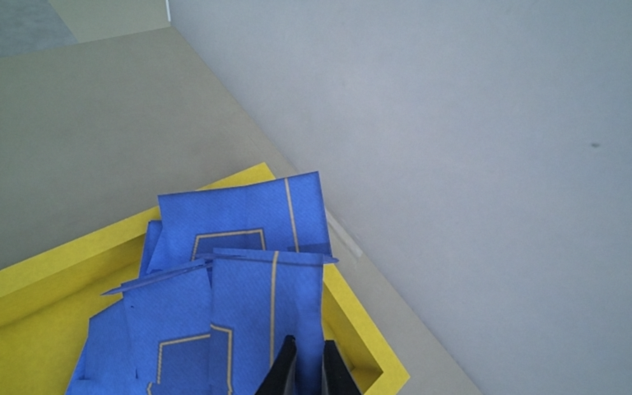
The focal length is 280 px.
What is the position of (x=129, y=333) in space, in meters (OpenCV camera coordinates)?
(-0.146, 0.106, 0.221)

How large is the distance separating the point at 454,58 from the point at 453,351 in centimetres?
39.1

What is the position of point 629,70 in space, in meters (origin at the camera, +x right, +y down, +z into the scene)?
(0.174, -0.070, 0.157)

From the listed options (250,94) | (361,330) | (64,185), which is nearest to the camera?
(361,330)

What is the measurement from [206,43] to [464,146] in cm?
43.0

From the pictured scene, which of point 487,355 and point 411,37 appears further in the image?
point 487,355

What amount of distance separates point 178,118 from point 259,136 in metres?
0.123

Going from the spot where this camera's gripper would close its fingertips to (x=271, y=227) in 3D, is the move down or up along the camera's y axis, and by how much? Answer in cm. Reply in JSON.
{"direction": "up", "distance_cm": 4.5}

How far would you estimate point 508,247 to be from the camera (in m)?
0.263

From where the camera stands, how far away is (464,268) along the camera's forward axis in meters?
0.314

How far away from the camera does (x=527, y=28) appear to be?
178 mm

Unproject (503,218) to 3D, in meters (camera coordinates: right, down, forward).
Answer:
(0.167, 0.019, 0.253)

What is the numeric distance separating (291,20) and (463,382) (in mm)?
507

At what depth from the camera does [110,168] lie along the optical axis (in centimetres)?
36.7

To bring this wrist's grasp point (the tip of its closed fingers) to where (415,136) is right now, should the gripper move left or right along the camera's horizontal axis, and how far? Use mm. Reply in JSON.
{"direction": "right", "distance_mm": 100}

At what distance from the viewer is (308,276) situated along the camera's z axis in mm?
145

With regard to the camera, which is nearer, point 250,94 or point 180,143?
point 180,143

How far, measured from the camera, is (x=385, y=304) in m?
0.402

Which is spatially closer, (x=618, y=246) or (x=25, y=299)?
(x=618, y=246)

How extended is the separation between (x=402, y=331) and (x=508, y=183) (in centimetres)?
25.5

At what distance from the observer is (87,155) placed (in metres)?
0.365

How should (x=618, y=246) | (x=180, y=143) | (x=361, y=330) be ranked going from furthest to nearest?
(x=180, y=143), (x=361, y=330), (x=618, y=246)

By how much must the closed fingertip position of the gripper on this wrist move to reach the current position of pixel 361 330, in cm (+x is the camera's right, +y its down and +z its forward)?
(5.2, 6.9, 17.0)

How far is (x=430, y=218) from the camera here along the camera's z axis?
312 millimetres

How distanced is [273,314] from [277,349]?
17 mm

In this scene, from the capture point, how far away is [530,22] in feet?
0.576

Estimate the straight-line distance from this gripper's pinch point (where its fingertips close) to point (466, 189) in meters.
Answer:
0.211
